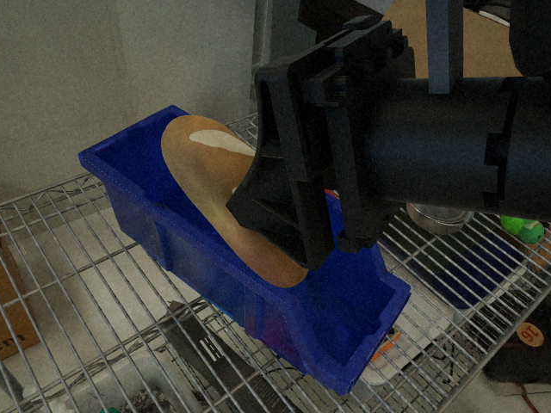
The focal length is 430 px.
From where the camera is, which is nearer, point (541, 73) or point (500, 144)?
point (541, 73)

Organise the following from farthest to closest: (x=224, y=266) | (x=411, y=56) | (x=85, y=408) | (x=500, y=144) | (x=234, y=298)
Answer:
(x=85, y=408)
(x=234, y=298)
(x=224, y=266)
(x=411, y=56)
(x=500, y=144)

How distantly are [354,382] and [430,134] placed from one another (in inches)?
11.02

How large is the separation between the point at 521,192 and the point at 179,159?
0.20 m

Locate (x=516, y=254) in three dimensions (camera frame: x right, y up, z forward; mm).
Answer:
(642, -127, 1127)

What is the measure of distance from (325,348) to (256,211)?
0.899 feet

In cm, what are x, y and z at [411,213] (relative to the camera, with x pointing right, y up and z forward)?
(19.8, -1.1, 62.3)

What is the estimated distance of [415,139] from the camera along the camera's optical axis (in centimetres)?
17.1

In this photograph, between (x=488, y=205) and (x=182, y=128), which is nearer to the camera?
(x=488, y=205)

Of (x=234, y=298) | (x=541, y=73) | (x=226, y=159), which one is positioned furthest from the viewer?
(x=234, y=298)

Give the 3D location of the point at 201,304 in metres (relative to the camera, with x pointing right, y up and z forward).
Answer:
(-0.088, -0.116, 0.517)

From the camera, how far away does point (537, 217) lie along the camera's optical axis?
0.16 m

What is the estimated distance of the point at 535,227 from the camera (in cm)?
60.3

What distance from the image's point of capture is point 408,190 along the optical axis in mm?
184

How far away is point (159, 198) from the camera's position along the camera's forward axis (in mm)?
587

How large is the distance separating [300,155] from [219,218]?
0.11 meters

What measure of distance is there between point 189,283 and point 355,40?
393mm

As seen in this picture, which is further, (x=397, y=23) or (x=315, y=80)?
(x=397, y=23)

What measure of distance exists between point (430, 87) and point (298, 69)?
5.4cm

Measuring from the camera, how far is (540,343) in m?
1.22

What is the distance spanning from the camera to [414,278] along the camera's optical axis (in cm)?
107.7

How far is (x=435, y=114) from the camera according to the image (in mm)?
167

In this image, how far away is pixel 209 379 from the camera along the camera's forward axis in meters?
0.99
